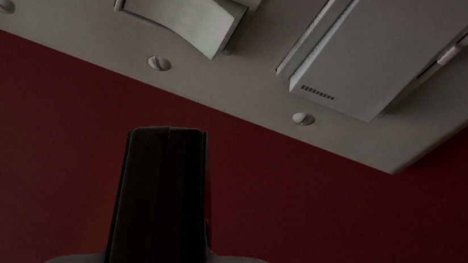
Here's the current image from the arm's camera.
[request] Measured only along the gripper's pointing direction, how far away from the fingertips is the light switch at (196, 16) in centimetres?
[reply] about 4.7 cm
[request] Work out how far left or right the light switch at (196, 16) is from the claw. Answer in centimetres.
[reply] right 0.3 cm
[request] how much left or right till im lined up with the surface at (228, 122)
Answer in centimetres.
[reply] right 1.2 cm
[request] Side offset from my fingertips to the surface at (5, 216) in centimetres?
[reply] left 10.7 cm
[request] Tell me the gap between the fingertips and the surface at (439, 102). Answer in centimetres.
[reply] about 8.1 cm
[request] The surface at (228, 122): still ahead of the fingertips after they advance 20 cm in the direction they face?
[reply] no
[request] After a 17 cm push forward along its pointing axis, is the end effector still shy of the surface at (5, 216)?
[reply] no
